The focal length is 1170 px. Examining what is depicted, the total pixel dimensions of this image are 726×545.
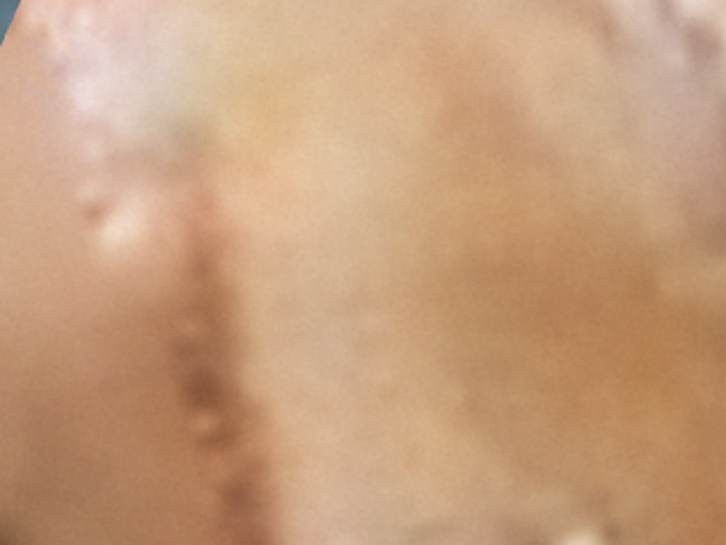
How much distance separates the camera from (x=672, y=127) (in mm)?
95

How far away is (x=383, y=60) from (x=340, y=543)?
0.04 meters

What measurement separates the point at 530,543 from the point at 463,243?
0.095 feet

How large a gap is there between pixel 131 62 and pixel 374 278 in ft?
0.09

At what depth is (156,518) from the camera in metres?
0.11

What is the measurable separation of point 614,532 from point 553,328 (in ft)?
0.07

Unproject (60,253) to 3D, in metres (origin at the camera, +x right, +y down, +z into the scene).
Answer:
(-0.026, -0.002, 0.105)

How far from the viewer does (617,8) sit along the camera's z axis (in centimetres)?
9.3

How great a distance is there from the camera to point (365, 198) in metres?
0.10

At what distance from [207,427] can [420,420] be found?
1.9 cm

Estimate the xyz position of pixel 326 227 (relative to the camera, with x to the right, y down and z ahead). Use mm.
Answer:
(-3, -4, 99)

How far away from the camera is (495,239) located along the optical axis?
0.323 feet

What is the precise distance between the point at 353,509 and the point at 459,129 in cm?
3.5

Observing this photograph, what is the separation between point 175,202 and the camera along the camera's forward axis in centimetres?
10.0

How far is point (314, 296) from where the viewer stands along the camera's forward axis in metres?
0.10

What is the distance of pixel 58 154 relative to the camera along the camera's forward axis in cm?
10.5

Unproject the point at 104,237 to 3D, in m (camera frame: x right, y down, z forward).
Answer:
(-0.022, -0.003, 0.102)

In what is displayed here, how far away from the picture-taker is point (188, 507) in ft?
0.35
